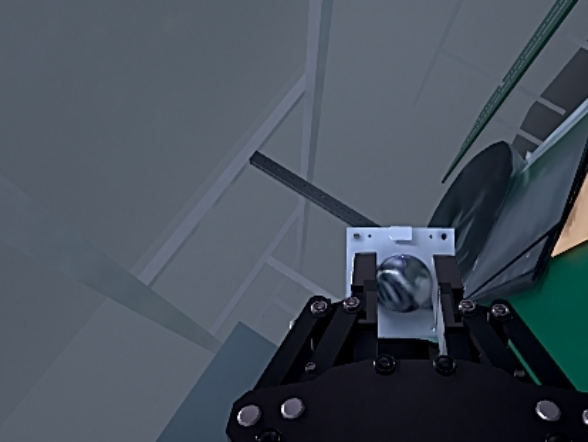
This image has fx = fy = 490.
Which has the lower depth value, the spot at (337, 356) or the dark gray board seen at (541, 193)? the spot at (337, 356)
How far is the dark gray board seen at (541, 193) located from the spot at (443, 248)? 41.4 inches
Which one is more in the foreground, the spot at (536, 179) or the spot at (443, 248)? the spot at (443, 248)
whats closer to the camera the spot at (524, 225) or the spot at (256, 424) the spot at (256, 424)
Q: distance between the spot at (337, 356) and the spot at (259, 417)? 1.1 inches
